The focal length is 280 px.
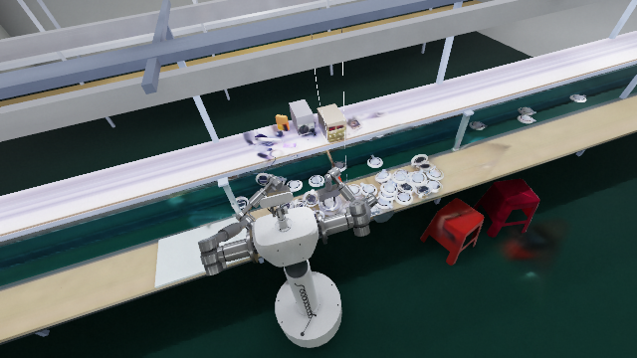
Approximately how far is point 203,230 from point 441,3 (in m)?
2.049

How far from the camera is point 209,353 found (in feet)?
7.310

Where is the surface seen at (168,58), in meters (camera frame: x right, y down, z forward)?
(-0.620, -0.501, 1.163)

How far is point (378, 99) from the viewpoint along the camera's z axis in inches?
92.32

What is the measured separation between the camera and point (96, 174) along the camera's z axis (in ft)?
6.561

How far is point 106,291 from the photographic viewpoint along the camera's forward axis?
184.8 centimetres

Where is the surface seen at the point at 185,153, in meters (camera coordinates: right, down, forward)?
(-0.982, -0.188, 2.075)

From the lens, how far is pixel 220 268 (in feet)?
4.637

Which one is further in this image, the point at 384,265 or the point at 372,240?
the point at 372,240

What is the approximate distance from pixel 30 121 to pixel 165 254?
1200 millimetres

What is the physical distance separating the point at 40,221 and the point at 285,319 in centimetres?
170.1

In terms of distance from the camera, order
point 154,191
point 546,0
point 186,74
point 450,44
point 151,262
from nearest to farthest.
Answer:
point 186,74 < point 546,0 < point 154,191 < point 151,262 < point 450,44

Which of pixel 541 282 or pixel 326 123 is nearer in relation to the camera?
pixel 326 123

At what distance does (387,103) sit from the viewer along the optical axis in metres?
2.293

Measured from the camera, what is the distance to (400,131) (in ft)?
8.960

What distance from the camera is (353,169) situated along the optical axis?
2447 mm

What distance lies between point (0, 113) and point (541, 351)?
10.852 feet
